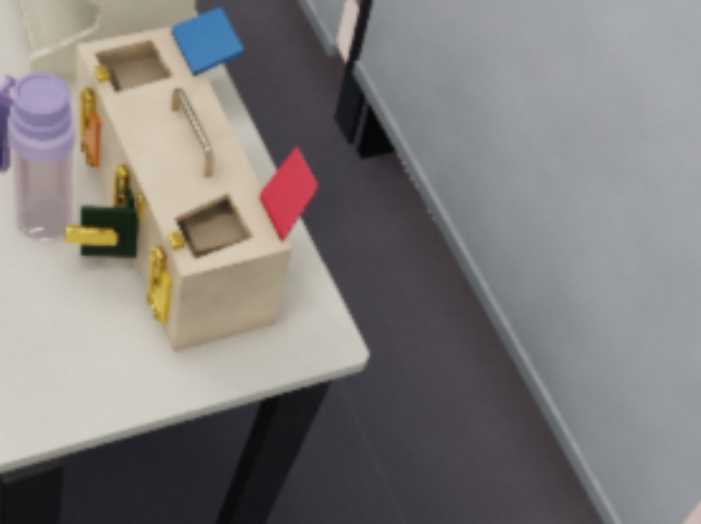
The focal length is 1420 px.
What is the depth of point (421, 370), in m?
2.297
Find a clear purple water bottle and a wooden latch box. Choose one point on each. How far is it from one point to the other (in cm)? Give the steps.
Clear purple water bottle: at (44, 180), depth ≈ 134.1 cm
Wooden latch box: at (153, 97), depth ≈ 137.9 cm
Offset across the image ≈ 13.1 cm
Depth offset = 137.9 − 134.1 = 3.8 cm
Straight-line distance = √(offset across the image² + depth offset²) = √(13.1² + 3.8²) = 13.6 cm
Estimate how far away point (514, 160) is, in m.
1.904
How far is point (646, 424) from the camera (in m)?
1.780
